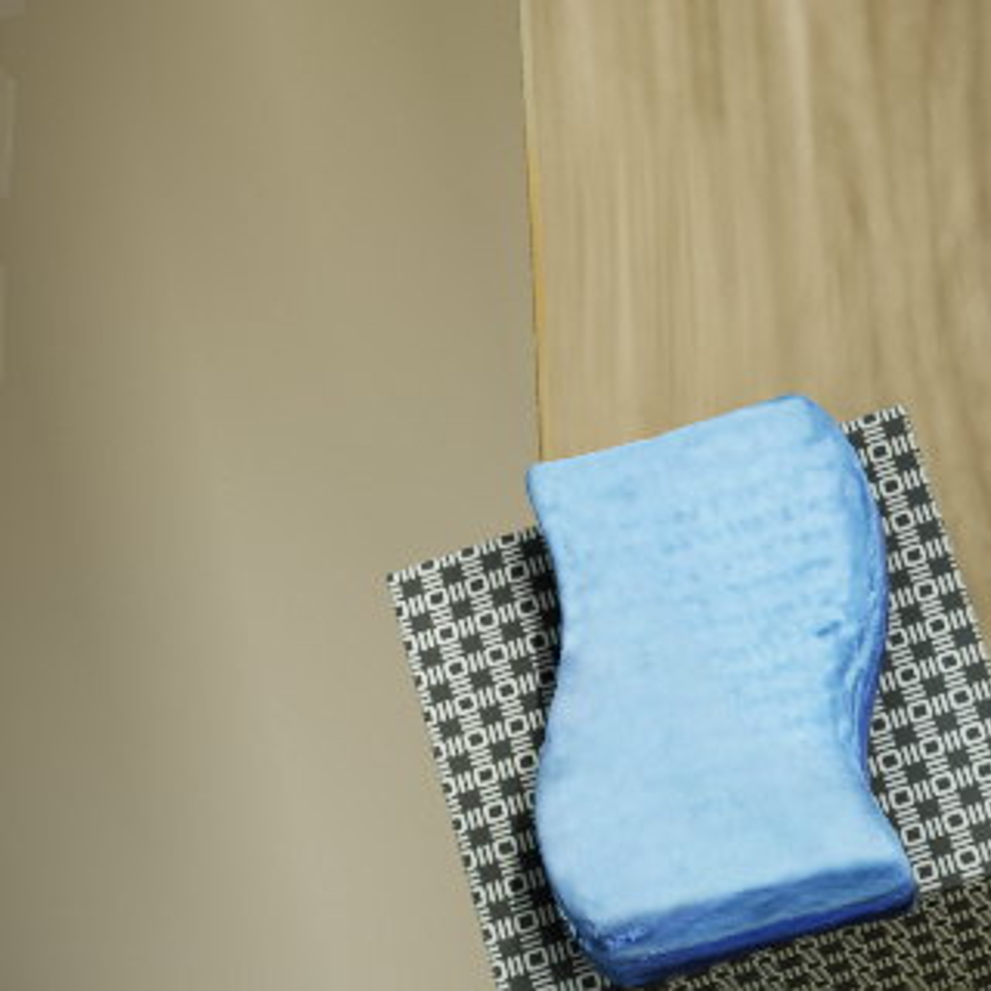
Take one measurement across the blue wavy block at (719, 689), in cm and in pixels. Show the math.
Real size ≈ 6.5 cm
Edges: (551, 704), (878, 676)
Apparent size = sqrt((878 - 551)^2 + (704 - 676)^2) = 328 px
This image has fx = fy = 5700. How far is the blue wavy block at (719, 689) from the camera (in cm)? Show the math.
Depth = focal length * real size / apparent size = 5700 * 6.5 / 328 = 113.0 cm
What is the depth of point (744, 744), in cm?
110.0
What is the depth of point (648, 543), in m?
1.126
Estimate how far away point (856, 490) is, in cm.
112.8
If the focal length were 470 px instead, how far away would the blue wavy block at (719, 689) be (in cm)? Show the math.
Depth = focal length * real size / apparent size = 470 * 6.5 / 328 = 9.3 cm
